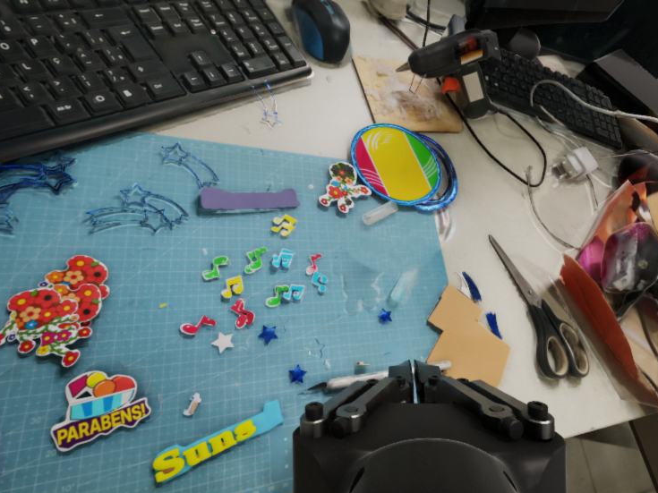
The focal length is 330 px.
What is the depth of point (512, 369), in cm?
35.5
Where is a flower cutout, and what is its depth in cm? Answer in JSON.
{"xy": [29, 309], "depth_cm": 21.7}
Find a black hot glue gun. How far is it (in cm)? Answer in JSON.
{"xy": [465, 48], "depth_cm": 40.4}
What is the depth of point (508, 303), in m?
0.39
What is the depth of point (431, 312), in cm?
33.4
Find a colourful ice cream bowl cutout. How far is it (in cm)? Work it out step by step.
Pixel: (116, 406)
Endpoints: (83, 373), (105, 434)
Size in pixels = sqrt((105 - 83)**2 + (434 - 373)**2) = 65 px
Real size ~ 4.2 cm
Depth = focal length * real size / size in pixels = 330 * 4.2 / 65 = 21.3 cm
